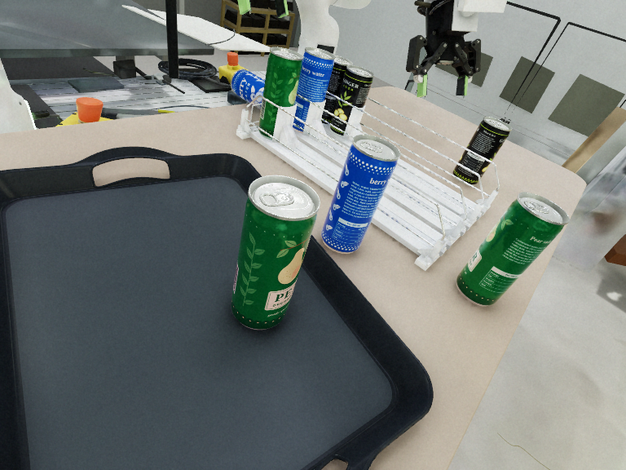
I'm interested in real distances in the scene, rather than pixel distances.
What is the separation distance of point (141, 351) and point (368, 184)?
25.3 centimetres

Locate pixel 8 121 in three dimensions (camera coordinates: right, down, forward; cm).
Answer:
(-48.5, -18.0, 55.3)

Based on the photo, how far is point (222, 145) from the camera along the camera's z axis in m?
0.551

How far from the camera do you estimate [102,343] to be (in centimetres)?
26.8

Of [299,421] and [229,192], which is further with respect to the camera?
[229,192]

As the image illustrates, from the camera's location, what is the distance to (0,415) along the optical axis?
211mm

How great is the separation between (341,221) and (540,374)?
64.82 inches

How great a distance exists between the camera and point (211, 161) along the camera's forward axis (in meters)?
0.471

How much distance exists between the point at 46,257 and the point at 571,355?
2.109 metres

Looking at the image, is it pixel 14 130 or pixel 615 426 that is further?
pixel 615 426

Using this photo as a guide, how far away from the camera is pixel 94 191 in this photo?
15.52 inches

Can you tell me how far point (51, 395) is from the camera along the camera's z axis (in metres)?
0.234

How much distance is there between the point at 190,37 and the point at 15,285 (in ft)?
3.551

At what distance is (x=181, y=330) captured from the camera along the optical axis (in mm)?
292

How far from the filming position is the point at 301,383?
28.3 centimetres

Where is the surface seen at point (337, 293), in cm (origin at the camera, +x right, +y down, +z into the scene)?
(2.5, 6.0, 35.6)
